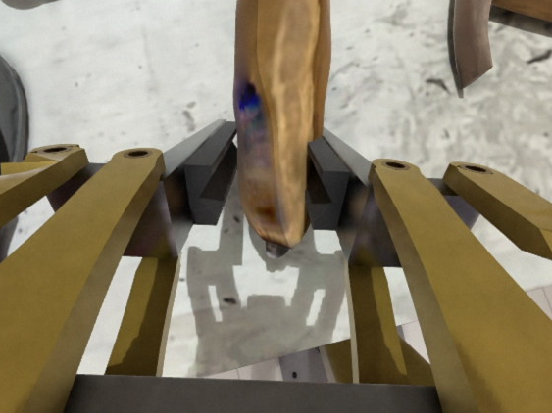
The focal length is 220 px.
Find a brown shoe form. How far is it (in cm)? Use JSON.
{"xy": [270, 193], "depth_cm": 8.6}
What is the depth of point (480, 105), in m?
0.157
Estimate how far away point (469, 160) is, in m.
0.154
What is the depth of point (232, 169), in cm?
10.4
